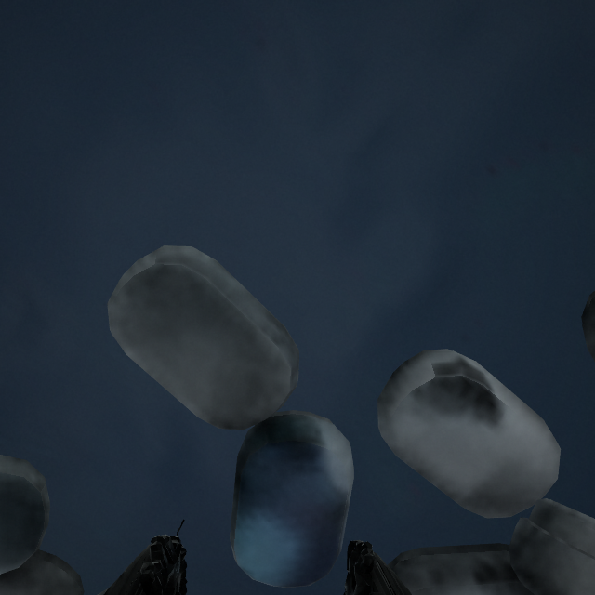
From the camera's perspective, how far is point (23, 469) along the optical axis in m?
0.106

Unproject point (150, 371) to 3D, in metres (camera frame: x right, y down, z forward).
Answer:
(-0.023, 0.012, 0.094)

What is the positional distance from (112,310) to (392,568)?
7.2cm

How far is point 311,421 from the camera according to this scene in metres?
0.103

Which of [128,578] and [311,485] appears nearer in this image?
[128,578]

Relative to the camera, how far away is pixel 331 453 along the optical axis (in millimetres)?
99

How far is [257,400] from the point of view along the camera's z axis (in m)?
0.094

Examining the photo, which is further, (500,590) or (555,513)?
(500,590)

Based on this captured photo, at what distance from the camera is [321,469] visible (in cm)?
9.8

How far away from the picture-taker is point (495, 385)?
0.096 meters

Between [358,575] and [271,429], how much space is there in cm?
2.7

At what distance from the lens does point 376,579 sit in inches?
3.28

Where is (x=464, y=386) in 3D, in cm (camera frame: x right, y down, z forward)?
(2.6, 1.4, 9.3)

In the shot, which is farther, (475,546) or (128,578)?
(475,546)

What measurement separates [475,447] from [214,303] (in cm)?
4.7

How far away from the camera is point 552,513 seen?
0.082m

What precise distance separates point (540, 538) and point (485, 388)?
0.023 m
